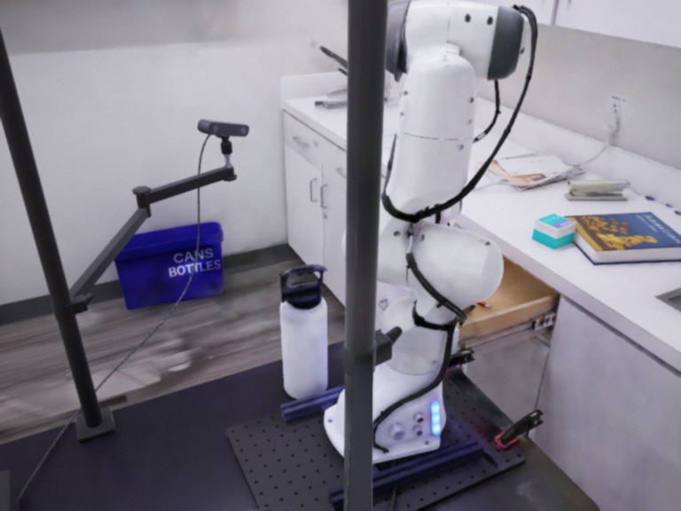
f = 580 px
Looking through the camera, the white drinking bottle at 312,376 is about 1.1 metres away.
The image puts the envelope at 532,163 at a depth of 1.9 metres.
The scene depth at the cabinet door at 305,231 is 2.8 metres.
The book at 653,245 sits 1.4 metres from the camera.
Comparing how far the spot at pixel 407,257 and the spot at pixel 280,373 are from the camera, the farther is the spot at pixel 280,373.
